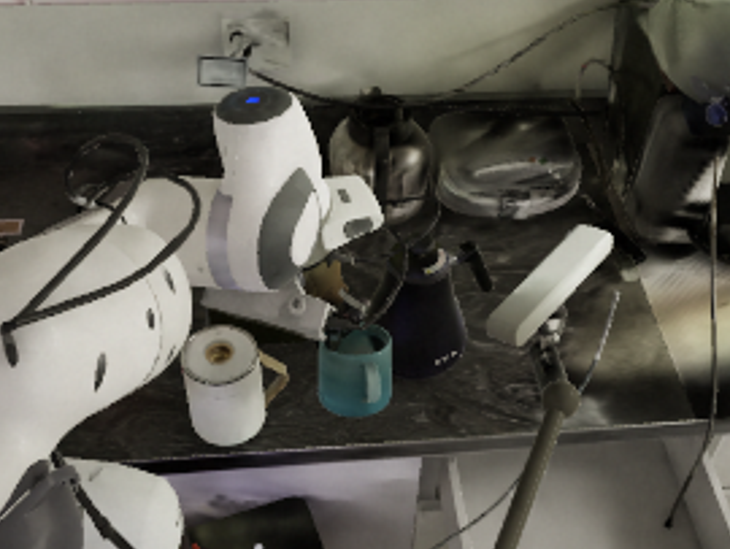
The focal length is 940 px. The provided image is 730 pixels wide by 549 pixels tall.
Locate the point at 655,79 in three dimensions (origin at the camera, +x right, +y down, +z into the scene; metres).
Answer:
(0.437, -0.291, 1.412)

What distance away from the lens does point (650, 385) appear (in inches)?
50.13

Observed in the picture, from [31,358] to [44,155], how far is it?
3.853 ft

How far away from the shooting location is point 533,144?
1492 mm

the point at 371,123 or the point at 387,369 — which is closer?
the point at 387,369

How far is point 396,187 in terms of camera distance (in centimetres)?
142.8

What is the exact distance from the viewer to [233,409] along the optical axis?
1.141 meters

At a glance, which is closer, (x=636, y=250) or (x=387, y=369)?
(x=387, y=369)

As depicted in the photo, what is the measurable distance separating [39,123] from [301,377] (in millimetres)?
630

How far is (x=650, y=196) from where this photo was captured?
141.3cm

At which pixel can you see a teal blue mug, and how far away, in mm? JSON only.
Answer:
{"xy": [358, 363], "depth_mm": 1029}

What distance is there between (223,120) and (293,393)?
1.738 ft

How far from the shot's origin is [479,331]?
4.392 ft

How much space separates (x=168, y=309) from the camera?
0.582 metres

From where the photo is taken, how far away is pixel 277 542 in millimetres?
1231

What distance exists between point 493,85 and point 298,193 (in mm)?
853

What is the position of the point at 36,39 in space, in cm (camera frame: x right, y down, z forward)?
(-49.3, -35.2, 145.4)

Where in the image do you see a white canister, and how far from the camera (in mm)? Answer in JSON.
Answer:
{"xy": [244, 401], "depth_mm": 1142}
